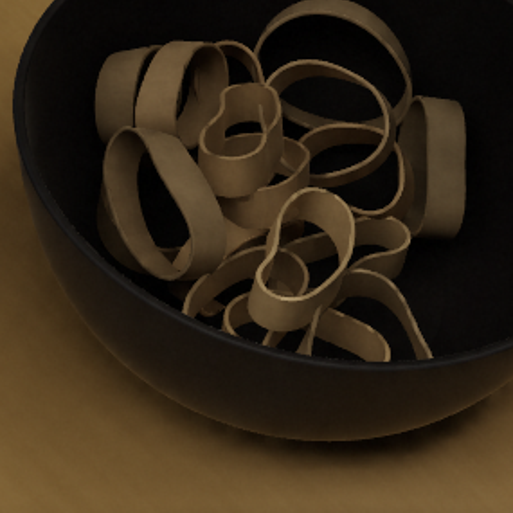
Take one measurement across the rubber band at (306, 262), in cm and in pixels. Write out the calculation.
Physical span ≈ 2.3 cm
Edge pixels: (266, 249), (343, 275)
Span in pixels = √((343 − 266)² + (275 − 249)²) = 81 px
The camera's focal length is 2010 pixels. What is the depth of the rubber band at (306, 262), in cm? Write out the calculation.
Distance = focal length × physical span / span in pixels = 2010 × 2.3 / 81 = 57.1 cm
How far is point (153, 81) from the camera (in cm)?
57.5
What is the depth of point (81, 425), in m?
0.545
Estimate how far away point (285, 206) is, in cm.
56.3
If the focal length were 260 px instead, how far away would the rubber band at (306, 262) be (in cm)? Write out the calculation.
Distance = focal length × physical span / span in pixels = 260 × 2.3 / 81 = 7.4 cm
